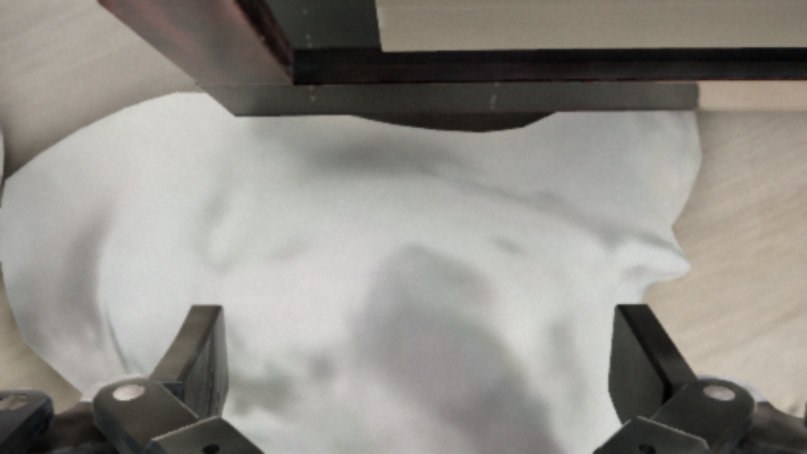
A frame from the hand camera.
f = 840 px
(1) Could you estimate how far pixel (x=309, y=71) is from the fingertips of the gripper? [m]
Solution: Around 0.065 metres to pixel (x=309, y=71).
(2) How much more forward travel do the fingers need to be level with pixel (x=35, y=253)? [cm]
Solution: Around 5.5 centimetres to go.
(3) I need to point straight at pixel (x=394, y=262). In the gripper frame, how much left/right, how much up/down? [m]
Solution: Move 0.006 metres left and 0.014 metres up.
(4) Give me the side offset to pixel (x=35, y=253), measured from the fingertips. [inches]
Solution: Just about 4.5 inches left.
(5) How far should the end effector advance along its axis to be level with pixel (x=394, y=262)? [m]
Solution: 0.005 metres along the approach axis.
